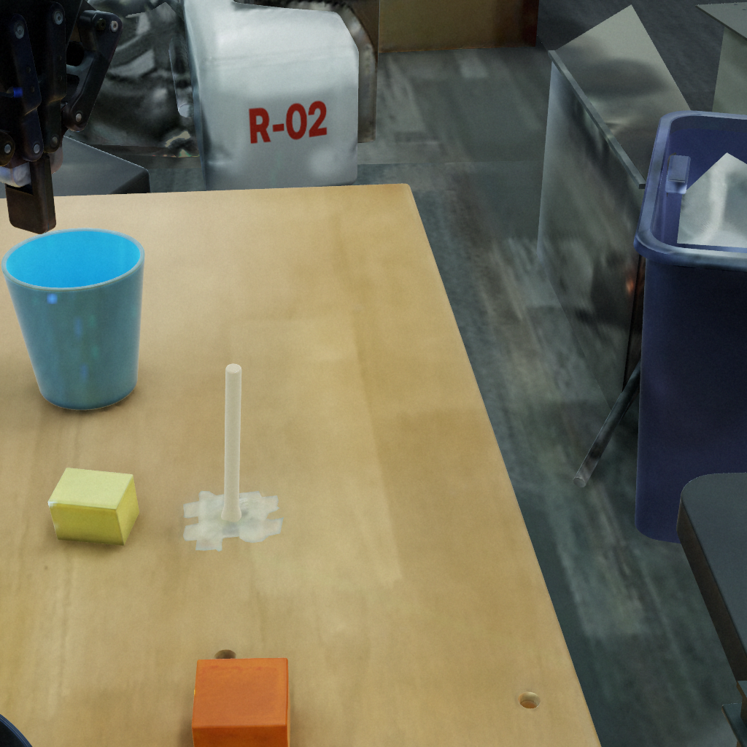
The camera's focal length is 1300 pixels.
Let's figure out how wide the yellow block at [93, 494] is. 35 mm
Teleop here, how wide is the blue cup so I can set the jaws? 67 mm
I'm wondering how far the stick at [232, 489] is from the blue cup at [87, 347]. 133 mm
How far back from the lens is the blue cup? 708 mm
